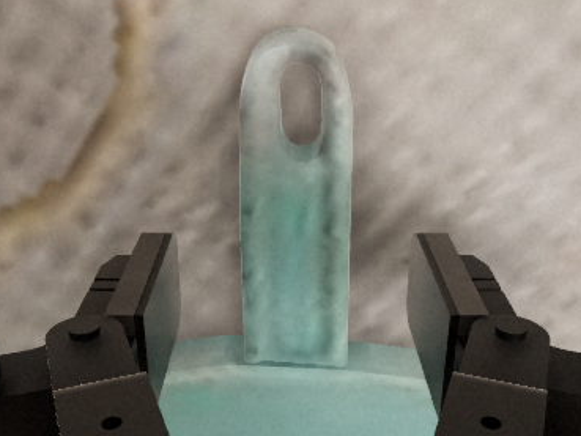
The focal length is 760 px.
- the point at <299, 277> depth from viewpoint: 17.0 cm.
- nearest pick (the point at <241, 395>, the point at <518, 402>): The point at <518, 402>.
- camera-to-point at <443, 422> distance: 9.0 cm.
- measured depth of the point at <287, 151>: 15.5 cm.
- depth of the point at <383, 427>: 19.4 cm.
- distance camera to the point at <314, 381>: 18.6 cm.
